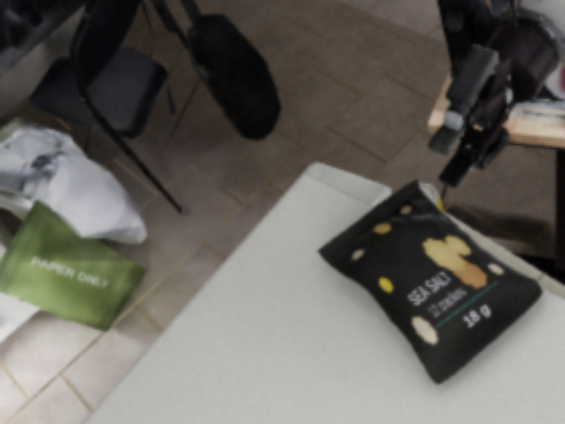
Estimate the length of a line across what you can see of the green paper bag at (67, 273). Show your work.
Real size ≈ 24.7 cm
Edges: (45, 310), (89, 238)
Size in the image = sqrt((89 - 45)^2 + (310 - 238)^2) = 84 px
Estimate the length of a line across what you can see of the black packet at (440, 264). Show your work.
Real size ≈ 10.9 cm
Edges: (385, 314), (472, 236)
Size in the image = sqrt((472 - 385)^2 + (314 - 236)^2) = 117 px
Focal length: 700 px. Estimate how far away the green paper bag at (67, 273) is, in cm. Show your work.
Depth = focal length * real size / size in the image = 700 * 24.7 / 84 = 205.8 cm
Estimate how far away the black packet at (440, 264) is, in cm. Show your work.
Depth = focal length * real size / size in the image = 700 * 10.9 / 117 = 65.2 cm
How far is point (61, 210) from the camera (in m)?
1.99
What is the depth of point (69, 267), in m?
2.07
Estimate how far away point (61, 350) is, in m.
2.27
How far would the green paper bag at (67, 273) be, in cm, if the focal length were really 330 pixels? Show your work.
Depth = focal length * real size / size in the image = 330 * 24.7 / 84 = 97.0 cm
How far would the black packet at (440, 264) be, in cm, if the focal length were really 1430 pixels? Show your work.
Depth = focal length * real size / size in the image = 1430 * 10.9 / 117 = 133.2 cm
